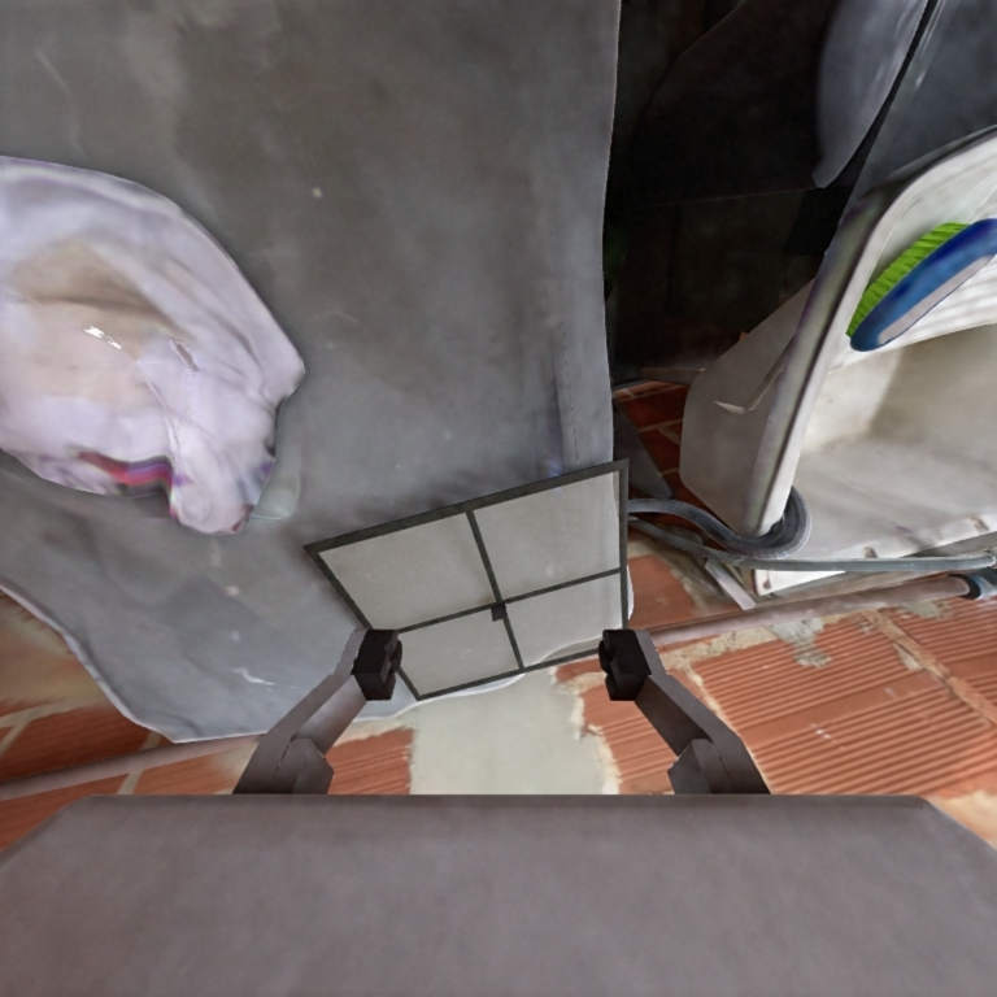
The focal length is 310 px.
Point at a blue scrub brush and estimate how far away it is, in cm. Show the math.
Location: (910, 291)
Edges: (900, 255), (939, 302)
Size in pixels = √((939 - 900)² + (302 - 255)²) = 61 px
Actual size ≈ 5.5 cm
Depth = focal length · actual size / size in pixels = 310 · 5.5 / 61 = 28.0 cm
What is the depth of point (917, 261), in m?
0.272
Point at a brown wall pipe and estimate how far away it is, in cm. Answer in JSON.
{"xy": [854, 603], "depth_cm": 44.6}
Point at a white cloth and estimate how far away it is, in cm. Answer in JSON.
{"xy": [117, 273], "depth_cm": 16.2}
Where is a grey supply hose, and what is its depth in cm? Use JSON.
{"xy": [821, 566], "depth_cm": 41.5}
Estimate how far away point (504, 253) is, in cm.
19.4
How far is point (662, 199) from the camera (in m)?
0.798
